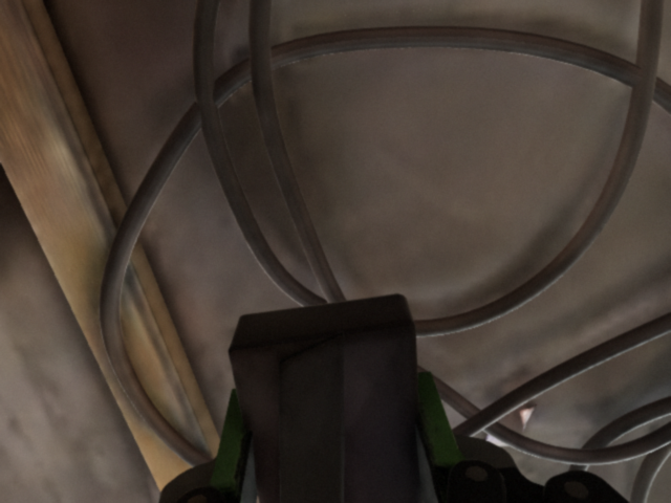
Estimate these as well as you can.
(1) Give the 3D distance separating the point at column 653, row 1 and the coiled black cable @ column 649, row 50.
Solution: roughly 1.9cm
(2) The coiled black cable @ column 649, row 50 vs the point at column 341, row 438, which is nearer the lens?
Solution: the point at column 341, row 438
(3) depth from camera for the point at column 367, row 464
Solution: roughly 13.3cm
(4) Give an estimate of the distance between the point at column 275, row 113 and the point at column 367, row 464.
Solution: roughly 13.9cm
